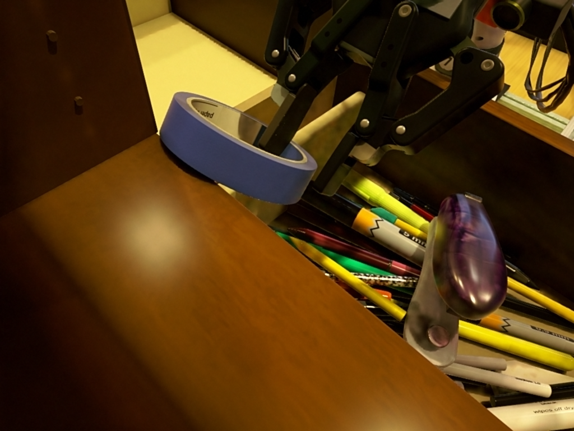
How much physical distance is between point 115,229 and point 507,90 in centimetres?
90.7

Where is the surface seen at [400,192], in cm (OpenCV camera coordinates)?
(10.4, -2.1, 38.1)

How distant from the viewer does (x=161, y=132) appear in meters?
0.24

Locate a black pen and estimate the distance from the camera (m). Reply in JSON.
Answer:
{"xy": [529, 308], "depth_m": 0.313}

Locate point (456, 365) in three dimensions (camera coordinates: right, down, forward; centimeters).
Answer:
(11.0, 9.7, 26.9)

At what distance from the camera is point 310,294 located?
0.18 m

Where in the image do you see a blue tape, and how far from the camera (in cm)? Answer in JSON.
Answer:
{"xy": [232, 136], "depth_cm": 21.9}

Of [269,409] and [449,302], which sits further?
[449,302]

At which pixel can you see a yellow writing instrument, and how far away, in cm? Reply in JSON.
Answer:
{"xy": [335, 269], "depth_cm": 29.4}

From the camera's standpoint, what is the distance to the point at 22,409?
0.15 m

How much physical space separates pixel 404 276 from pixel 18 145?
250 mm

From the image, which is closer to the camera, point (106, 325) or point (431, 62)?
point (106, 325)

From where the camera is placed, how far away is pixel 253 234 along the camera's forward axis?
0.667 feet

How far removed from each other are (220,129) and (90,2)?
7.9 cm

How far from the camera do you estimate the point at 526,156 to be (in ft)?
0.95

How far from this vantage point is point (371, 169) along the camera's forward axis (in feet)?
1.33

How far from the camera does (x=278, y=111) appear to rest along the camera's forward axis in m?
0.24

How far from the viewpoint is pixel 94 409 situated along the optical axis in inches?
5.98

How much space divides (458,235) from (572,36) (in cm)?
15.9

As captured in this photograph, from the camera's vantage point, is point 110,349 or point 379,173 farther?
point 379,173
